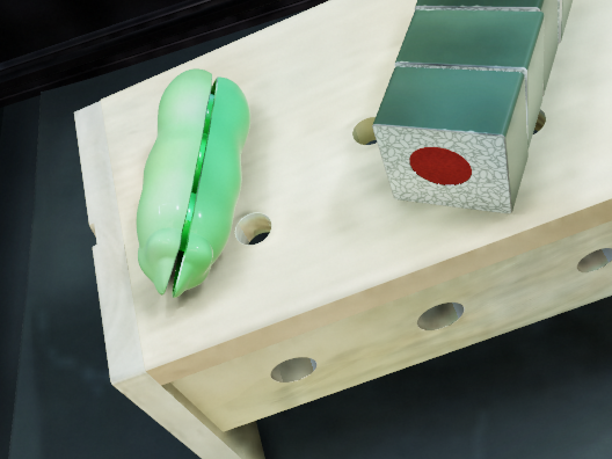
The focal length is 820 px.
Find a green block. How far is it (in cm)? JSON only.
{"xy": [459, 155], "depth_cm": 22.4}
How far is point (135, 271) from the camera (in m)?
0.28
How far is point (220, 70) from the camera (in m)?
0.31
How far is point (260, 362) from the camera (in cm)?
27.7
